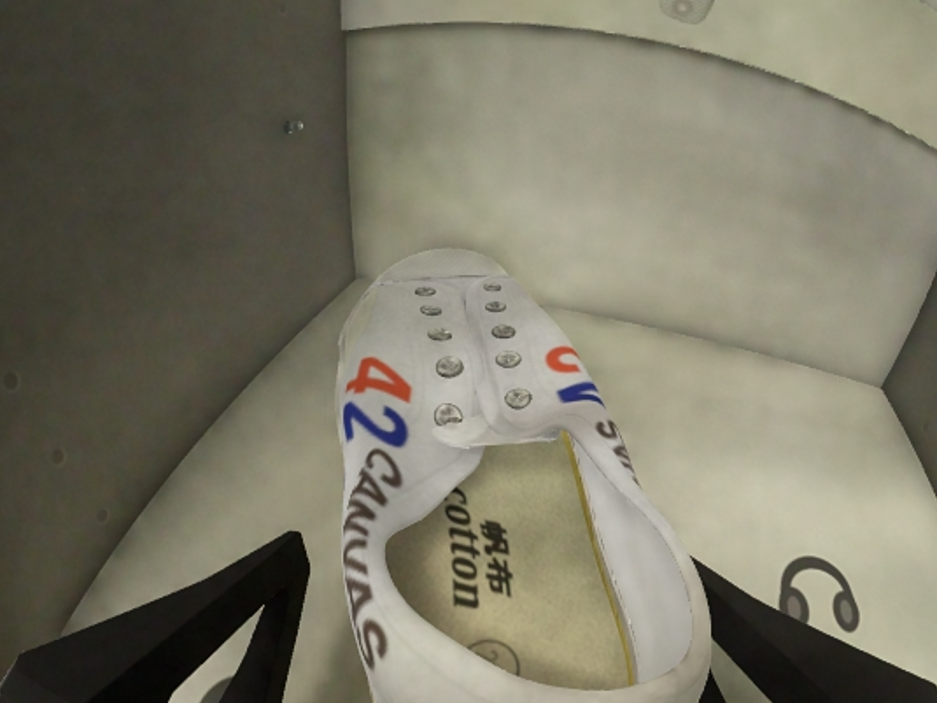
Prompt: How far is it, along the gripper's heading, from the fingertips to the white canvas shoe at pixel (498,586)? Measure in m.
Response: approx. 0.005 m

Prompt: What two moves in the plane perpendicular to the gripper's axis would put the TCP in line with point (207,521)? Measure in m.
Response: 0.103 m to the left and 0.018 m down

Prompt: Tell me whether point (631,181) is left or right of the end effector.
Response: right

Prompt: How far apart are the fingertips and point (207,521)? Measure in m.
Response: approx. 0.109 m

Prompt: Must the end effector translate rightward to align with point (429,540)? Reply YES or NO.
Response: NO

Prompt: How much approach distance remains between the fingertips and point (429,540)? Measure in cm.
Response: approx. 1.7 cm

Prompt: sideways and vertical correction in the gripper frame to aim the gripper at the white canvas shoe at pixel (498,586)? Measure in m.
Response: 0.004 m to the right and 0.015 m down

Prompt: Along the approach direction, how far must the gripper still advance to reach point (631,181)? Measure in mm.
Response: approx. 160 mm

